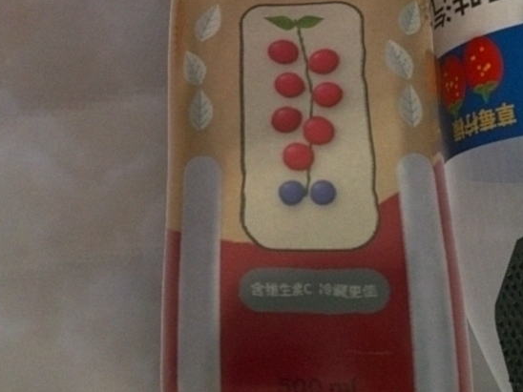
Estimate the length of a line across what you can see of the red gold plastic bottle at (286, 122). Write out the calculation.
True span ≈ 5.8 cm
Edges: (167, 122), (438, 122)
Apparent span = 438 - 167 = 271 px
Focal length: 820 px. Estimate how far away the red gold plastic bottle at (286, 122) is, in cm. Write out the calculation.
Depth = focal length × true span / apparent span = 820 × 5.8 / 271 = 17.5 cm
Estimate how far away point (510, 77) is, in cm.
18.3
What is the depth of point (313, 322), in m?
0.16
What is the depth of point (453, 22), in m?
0.20
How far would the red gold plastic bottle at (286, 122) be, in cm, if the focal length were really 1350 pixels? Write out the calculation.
Depth = focal length × true span / apparent span = 1350 × 5.8 / 271 = 28.9 cm
